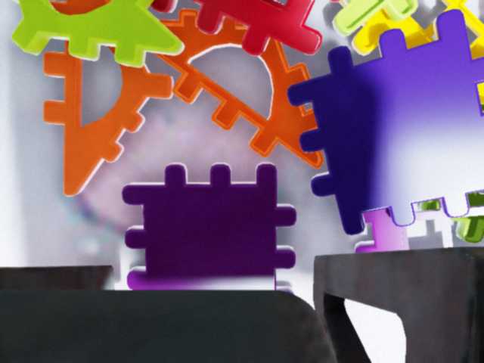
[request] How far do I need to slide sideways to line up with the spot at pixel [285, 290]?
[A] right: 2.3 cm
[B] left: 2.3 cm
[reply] [A] right: 2.3 cm
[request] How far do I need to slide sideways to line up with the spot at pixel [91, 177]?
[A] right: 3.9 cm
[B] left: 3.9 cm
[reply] [B] left: 3.9 cm
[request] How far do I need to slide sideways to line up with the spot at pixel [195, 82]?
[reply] Left: 0.5 cm
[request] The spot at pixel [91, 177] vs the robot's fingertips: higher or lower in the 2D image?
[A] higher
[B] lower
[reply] [A] higher
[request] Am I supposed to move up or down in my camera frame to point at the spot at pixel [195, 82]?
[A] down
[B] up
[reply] [B] up
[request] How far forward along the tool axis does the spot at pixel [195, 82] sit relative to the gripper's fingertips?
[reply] 0.7 cm
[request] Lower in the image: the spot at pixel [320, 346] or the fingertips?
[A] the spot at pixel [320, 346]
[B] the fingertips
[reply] [A] the spot at pixel [320, 346]
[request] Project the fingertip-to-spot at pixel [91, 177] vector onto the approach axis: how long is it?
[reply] 0.9 cm
